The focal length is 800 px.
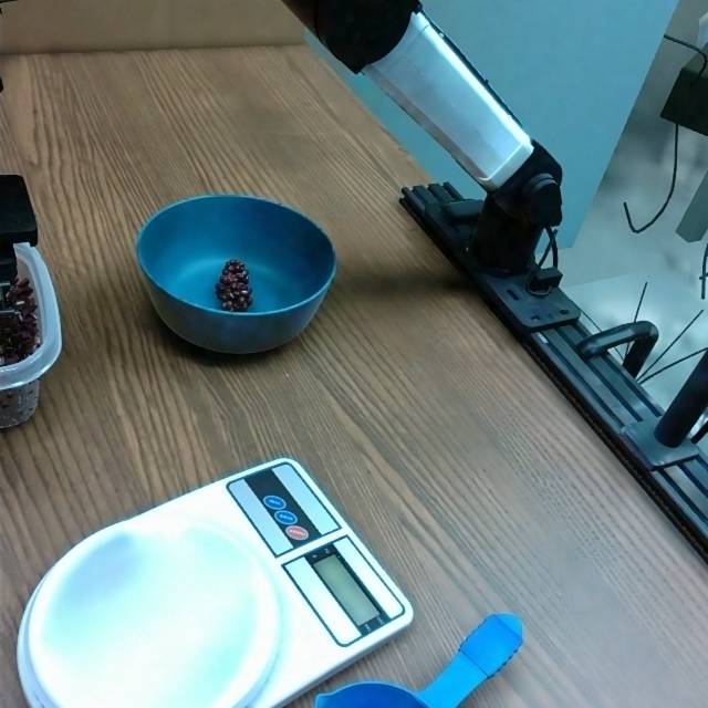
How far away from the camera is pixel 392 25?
512mm

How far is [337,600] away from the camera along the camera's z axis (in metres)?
0.511

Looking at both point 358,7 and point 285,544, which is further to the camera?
point 285,544

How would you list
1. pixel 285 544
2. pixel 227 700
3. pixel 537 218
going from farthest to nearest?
pixel 537 218 > pixel 285 544 > pixel 227 700

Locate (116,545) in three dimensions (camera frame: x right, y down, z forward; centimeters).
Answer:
(-14.6, 11.8, 49.3)

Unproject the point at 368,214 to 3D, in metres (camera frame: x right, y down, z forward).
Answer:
(0.016, -0.153, 0.877)

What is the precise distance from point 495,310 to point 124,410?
363 mm

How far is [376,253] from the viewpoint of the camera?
0.825 meters

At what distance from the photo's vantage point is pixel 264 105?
101.7cm

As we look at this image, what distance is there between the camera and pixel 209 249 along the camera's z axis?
2.481 feet

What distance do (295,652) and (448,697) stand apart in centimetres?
9.3

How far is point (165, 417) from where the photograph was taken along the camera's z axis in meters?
0.622

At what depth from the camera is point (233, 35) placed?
43.87 inches

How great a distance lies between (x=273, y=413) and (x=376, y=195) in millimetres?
359

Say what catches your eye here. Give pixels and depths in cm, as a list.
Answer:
- white scale [172,582]: 48.1 cm
- blue bowl [202,226]: 74.2 cm

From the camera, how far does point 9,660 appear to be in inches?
18.51

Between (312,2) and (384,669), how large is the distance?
41.7 cm

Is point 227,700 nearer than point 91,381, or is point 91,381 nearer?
point 227,700
